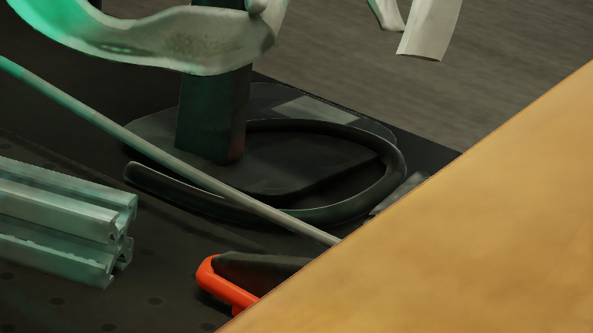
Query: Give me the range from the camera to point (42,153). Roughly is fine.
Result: Around 76 centimeters.
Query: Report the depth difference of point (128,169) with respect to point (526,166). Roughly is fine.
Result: Approximately 22 centimeters.
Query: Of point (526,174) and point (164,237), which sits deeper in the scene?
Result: Point (164,237) lies farther out.
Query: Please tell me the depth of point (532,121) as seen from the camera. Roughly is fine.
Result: The depth is 58 centimeters.
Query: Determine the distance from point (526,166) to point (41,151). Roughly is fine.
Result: ~28 centimeters
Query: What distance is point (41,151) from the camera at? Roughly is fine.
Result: Around 77 centimeters.
